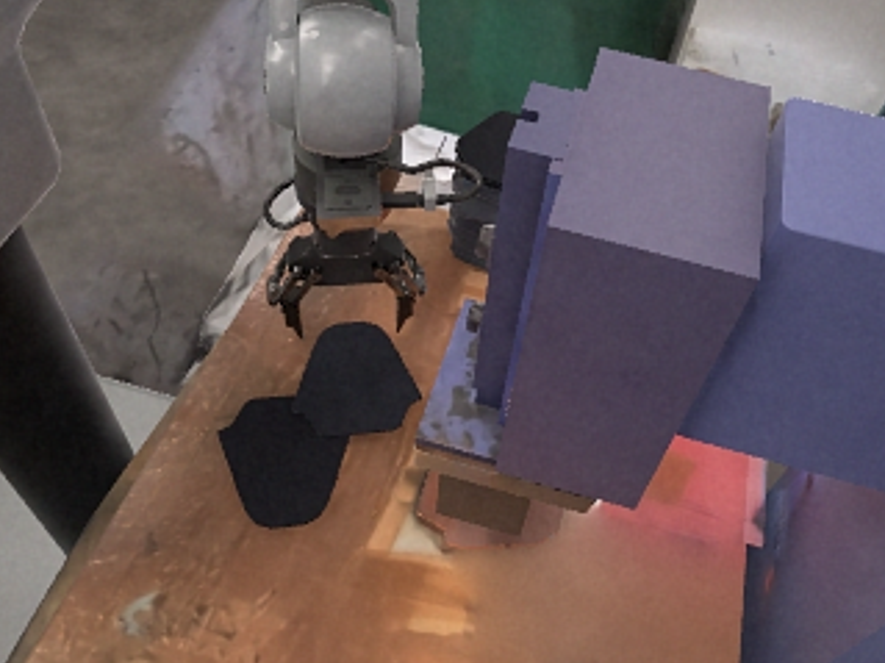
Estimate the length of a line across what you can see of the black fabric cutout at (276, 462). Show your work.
Actual size ≈ 8.6 cm
Endpoints: (244, 504), (309, 421)
Size in pixels = √((309 − 244)² + (504 − 421)²) = 105 px
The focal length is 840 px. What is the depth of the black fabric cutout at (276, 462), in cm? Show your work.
Depth = focal length × actual size / size in pixels = 840 × 8.6 / 105 = 68.8 cm
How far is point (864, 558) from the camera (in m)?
0.53
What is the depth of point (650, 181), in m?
0.37
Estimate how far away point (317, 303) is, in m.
0.80
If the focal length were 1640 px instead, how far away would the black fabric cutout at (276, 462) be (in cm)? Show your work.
Depth = focal length × actual size / size in pixels = 1640 × 8.6 / 105 = 134.3 cm
